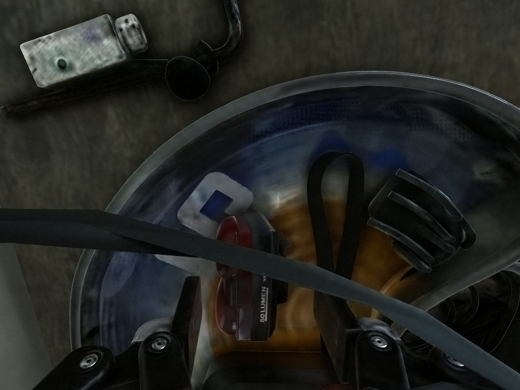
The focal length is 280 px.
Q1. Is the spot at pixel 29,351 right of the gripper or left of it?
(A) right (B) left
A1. (B) left

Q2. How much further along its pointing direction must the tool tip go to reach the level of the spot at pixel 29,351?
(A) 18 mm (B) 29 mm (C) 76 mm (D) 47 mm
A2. (D) 47 mm

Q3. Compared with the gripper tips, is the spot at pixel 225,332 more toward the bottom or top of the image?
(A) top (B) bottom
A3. (B) bottom

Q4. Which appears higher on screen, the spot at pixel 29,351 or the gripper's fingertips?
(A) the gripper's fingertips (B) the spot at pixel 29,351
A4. (A) the gripper's fingertips

